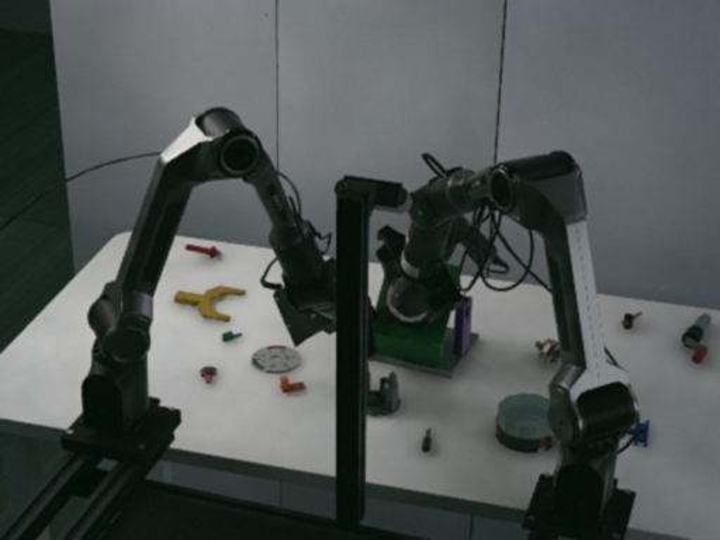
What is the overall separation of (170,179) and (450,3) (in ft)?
2.455

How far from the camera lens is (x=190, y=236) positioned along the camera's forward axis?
8.700ft

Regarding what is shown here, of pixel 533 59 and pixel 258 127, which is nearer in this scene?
pixel 533 59

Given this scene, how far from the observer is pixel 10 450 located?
2.126 meters

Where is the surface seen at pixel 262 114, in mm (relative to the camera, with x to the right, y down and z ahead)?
(-172, -273, 2513)

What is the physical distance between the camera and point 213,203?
2.611m

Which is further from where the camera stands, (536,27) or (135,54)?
(135,54)

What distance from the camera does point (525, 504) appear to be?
6.134 ft

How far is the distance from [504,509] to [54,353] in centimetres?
75.5

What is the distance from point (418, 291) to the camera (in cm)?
219.1

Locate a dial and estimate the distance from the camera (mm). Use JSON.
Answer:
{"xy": [288, 364], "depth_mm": 2161}

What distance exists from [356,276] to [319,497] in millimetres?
1317

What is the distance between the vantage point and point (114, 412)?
1.846m

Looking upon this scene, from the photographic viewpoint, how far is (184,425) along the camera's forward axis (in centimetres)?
202.3

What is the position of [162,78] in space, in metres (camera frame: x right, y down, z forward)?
(-0.348, -0.338, 2.513)

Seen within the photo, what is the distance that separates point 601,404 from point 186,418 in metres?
0.638

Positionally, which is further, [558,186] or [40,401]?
[40,401]

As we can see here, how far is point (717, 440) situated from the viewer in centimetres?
200.2
